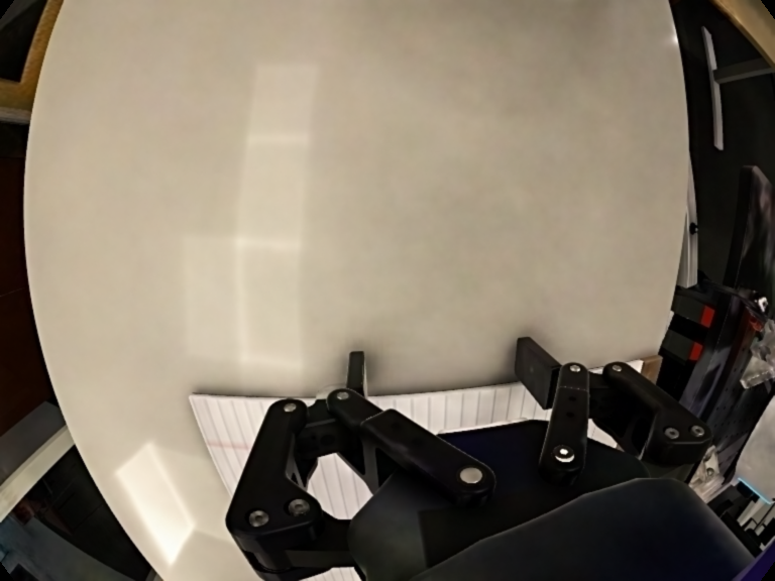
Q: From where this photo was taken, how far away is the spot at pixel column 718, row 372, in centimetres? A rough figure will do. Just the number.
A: 23
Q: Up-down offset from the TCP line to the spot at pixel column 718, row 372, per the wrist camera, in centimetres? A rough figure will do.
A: 7 down
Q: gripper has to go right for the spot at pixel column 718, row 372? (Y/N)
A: Y
